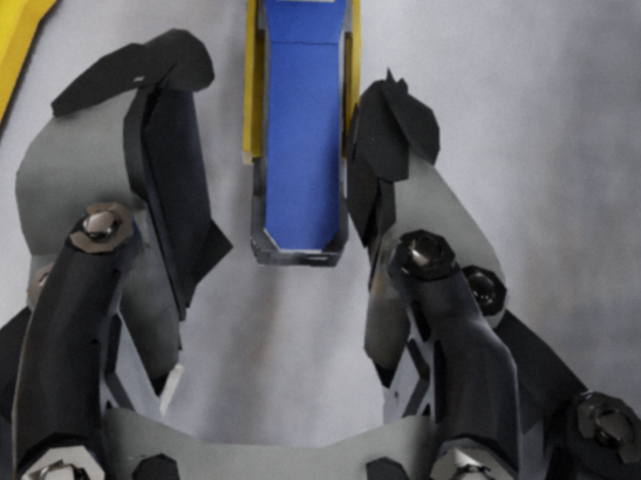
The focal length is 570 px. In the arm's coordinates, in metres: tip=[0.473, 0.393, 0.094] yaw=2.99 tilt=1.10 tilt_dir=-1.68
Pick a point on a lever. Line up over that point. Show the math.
Lever: pixel (301, 48)
Spot straight below the gripper: (285, 122)
Offset right in the picture ≈ 0.005 m
Offset up in the picture ≈ 0.021 m
Picture right, in the arm's axes = (cos(yaw), sin(yaw)) = (cos(2.99), sin(2.99)) = (-0.989, 0.151)
Picture up, in the arm's axes = (-sin(yaw), cos(yaw)) = (-0.151, -0.989)
Move = offset right * picture right + offset up * picture up = 0.005 * (-0.989, 0.151) + 0.021 * (-0.151, -0.989) = (-0.008, -0.020) m
Goal = tip + move = (0.473, 0.393) + (-0.008, -0.020) = (0.465, 0.373) m
Distance to move = sqrt((-0.008)^2 + (-0.020)^2) = 0.022 m
Lined up before moving (within 0.02 m)? 0.022 >= 0.02, so no
